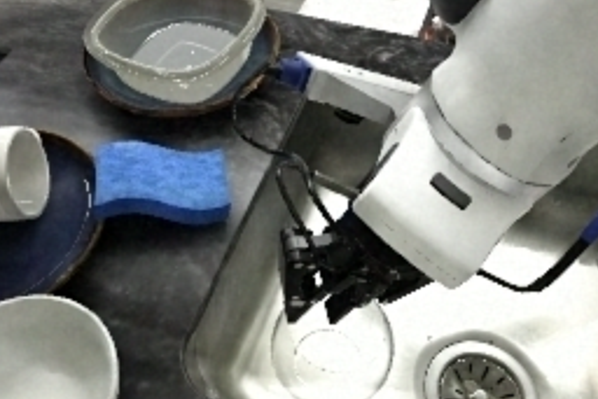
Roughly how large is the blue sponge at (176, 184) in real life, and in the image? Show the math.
Physical size ≈ 11.4 cm
Edges: (95, 178), (228, 188)
Apparent size = √((228 - 95)² + (188 - 178)²) = 133 px
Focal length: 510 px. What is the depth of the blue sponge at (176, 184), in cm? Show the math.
Distance from the camera = focal length × physical size / apparent size = 510 × 11.4 / 133 = 43.7 cm
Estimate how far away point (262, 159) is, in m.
0.52
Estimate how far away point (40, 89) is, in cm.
57.9
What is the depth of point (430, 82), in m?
0.27
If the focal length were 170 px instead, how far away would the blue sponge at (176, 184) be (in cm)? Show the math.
Distance from the camera = focal length × physical size / apparent size = 170 × 11.4 / 133 = 14.6 cm
